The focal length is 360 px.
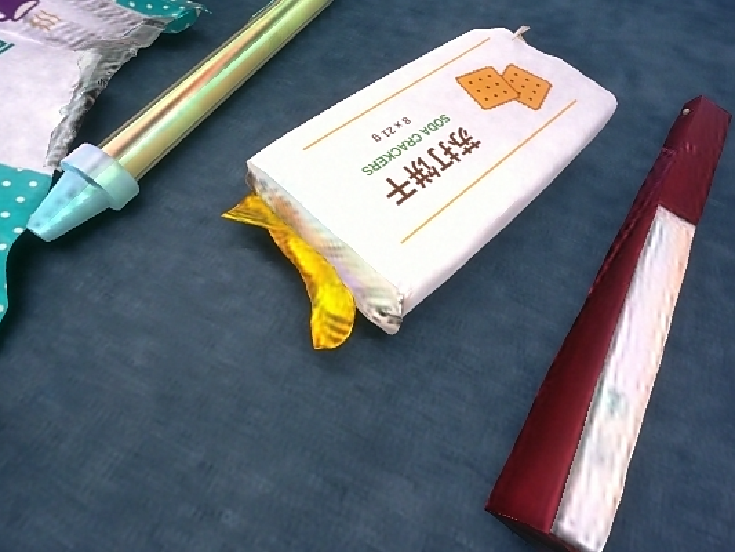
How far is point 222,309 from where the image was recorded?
16.7cm

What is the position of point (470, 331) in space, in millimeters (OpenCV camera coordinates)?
(51, 28, 182)

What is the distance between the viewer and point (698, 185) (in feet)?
0.759

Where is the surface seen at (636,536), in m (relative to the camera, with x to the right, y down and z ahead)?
(0.111, 0.108, 0.155)

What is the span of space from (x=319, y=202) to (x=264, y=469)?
11.0 centimetres

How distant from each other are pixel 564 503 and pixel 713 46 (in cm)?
41.5

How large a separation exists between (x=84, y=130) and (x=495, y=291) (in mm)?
244

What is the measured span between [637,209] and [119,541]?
0.305 meters

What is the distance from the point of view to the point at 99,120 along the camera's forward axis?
20.1cm

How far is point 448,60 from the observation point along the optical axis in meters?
0.195

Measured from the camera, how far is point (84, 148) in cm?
15.8

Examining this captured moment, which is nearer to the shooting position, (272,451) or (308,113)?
(272,451)

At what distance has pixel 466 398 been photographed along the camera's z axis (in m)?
0.168

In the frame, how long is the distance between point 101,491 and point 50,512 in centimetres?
1.7

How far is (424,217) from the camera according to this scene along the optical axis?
0.150 m

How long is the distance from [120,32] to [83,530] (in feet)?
0.808

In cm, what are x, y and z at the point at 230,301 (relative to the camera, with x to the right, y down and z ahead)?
(-6.5, 1.2, 16.9)

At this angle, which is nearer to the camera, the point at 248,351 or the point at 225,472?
the point at 225,472

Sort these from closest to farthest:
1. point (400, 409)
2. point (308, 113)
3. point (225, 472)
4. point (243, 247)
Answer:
point (225, 472), point (400, 409), point (243, 247), point (308, 113)

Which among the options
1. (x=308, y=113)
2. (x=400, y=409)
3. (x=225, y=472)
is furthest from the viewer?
(x=308, y=113)

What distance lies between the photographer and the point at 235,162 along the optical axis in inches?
7.99

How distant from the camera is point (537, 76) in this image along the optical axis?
0.199 metres

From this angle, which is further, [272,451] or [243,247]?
[243,247]
